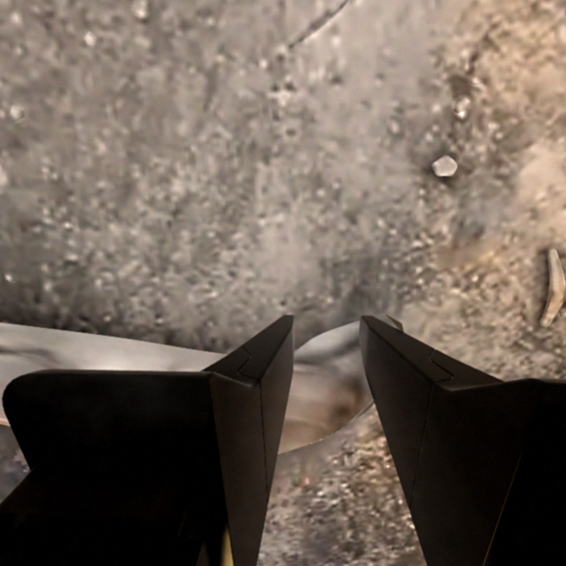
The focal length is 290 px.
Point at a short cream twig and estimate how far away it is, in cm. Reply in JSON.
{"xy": [553, 260], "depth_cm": 17.6}
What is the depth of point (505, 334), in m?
0.187
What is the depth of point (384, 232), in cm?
17.3
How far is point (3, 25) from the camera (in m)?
0.149
